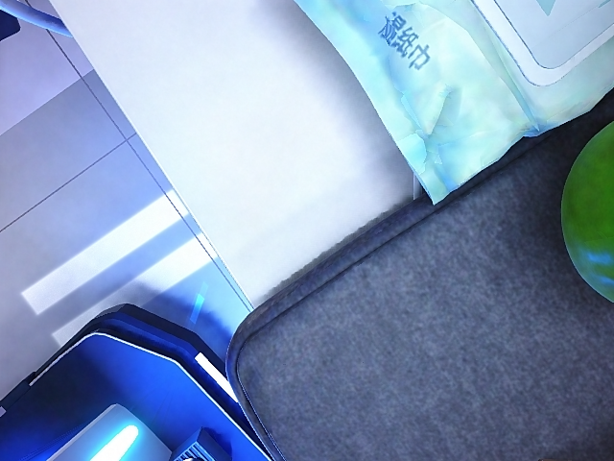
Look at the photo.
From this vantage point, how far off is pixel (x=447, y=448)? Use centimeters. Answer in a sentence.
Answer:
Pixel (x=447, y=448) lies at roughly 27.8 centimeters from the camera.
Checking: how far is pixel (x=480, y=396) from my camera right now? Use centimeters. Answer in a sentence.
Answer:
Relative to the camera, pixel (x=480, y=396) sits at a depth of 27.6 centimeters.
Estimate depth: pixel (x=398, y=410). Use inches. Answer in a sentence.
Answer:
The camera sees pixel (x=398, y=410) at a depth of 10.8 inches.
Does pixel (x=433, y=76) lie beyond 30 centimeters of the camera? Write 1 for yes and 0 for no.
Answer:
0
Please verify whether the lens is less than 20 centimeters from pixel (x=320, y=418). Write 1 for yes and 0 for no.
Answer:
0
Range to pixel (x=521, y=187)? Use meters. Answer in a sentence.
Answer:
Seen from the camera, pixel (x=521, y=187) lies at a depth of 0.264 meters.
